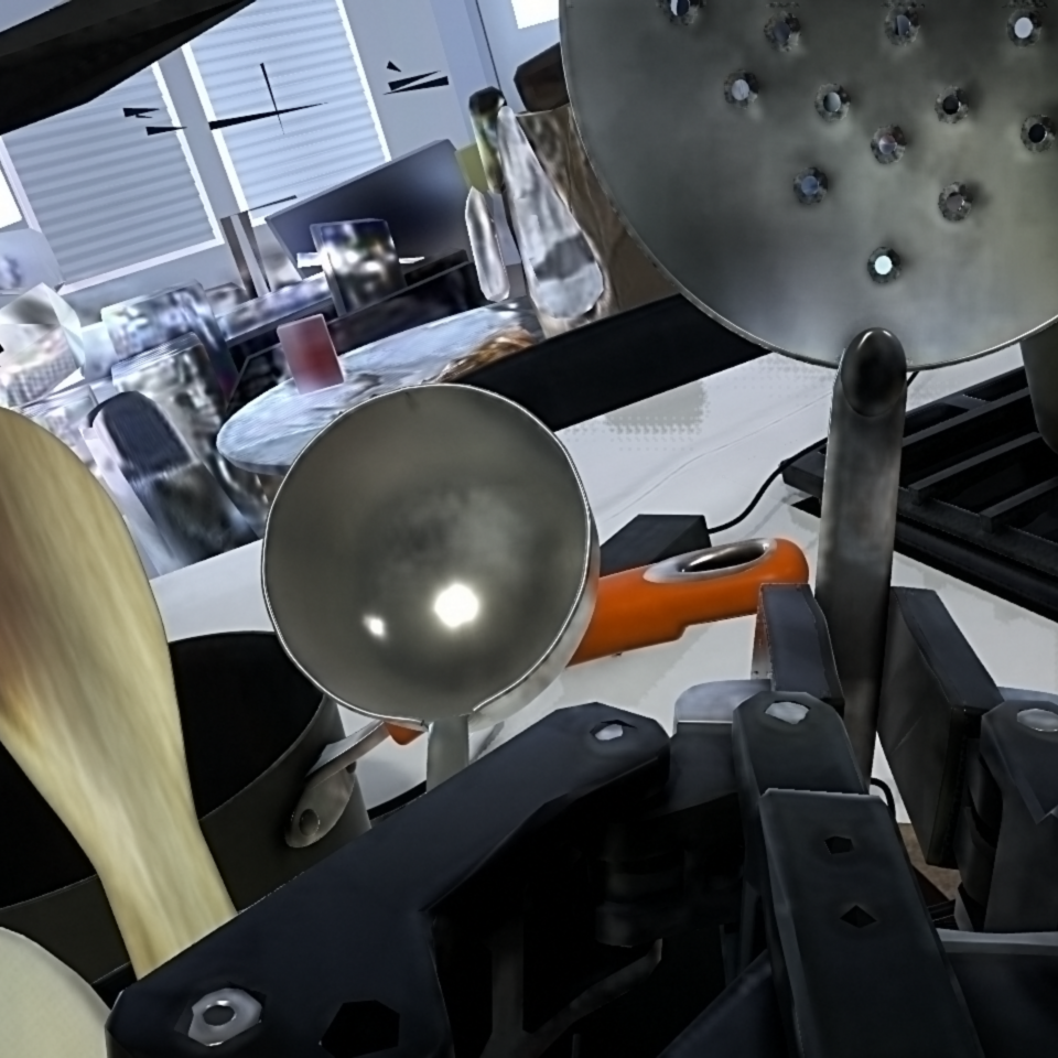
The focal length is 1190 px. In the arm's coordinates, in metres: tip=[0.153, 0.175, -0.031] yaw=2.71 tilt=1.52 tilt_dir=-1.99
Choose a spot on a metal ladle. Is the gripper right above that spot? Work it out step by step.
Metal ladle: at (387, 614)
Where the gripper would land: (908, 993)
Error right in the image ≈ -0.093 m
Error up in the image ≈ 0.090 m
Image right, in the arm's axes = (cos(yaw), sin(yaw)) = (cos(2.71), sin(2.71)) = (-0.908, 0.418)
Image up, in the arm's axes = (-sin(yaw), cos(yaw)) = (-0.418, -0.908)
Move = error right × image right + error up × image up = -0.093 × (-0.908, 0.418) + 0.090 × (-0.418, -0.908) = (0.047, -0.121) m
Target = tip + move = (0.153, 0.175) + (0.047, -0.121) = (0.200, 0.054) m
Length of the move = √(0.047² + (-0.121)²) = 0.130 m
Lined up (within 0.02 m)? 0.130 ≥ 0.02, so no
